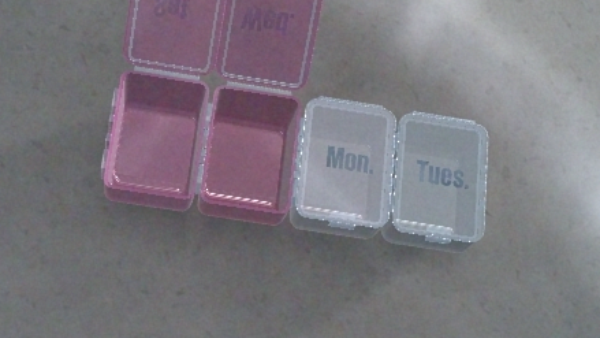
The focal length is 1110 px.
Depth to the plastic pill container at pixel (176,129), please. Give it in centimetres. Answer: 35.2cm
What's the distance from my viewpoint to the spot at pixel (518,247) in centimetres? Answer: 36.1cm
Estimate depth: the spot at pixel (315,73). Give it in centimetres. Answer: 37.0cm
Quick one: depth of the spot at pixel (151,312) in centimetres? Answer: 33.2cm
